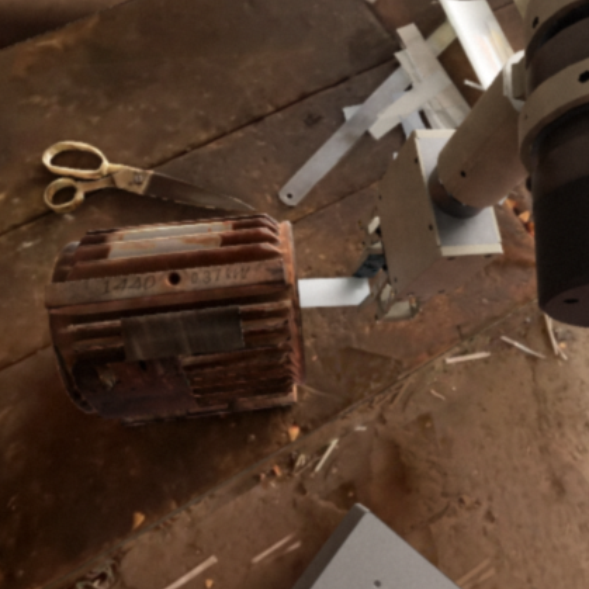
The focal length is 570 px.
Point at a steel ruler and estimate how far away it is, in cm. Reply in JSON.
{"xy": [391, 85], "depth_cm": 65.5}
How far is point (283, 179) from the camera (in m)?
0.612
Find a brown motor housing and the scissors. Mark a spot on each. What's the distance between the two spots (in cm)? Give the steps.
Brown motor housing: pixel (167, 336), depth: about 39.5 cm
Scissors: pixel (156, 180), depth: about 59.2 cm
Gap across the image: about 15.8 cm
Depth gap = 59.2 - 39.5 = 19.7 cm
Distance = sqrt(gap across the image^2 + depth gap^2) = sqrt(15.8^2 + 19.7^2) = 25.3 cm
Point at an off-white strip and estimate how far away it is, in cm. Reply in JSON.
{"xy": [418, 42], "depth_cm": 67.2}
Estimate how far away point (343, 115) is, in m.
0.641
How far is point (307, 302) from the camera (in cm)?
48.4
